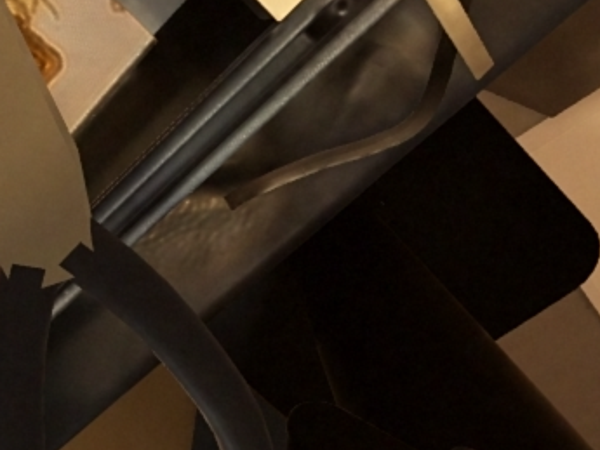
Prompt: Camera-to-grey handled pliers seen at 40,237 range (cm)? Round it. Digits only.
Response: 5

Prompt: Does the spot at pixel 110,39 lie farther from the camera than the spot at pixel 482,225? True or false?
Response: False.

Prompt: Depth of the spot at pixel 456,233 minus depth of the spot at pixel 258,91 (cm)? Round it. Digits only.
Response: 60

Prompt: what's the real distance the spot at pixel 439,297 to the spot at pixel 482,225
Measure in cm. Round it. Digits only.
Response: 30

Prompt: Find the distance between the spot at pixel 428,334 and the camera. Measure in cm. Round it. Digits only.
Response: 42

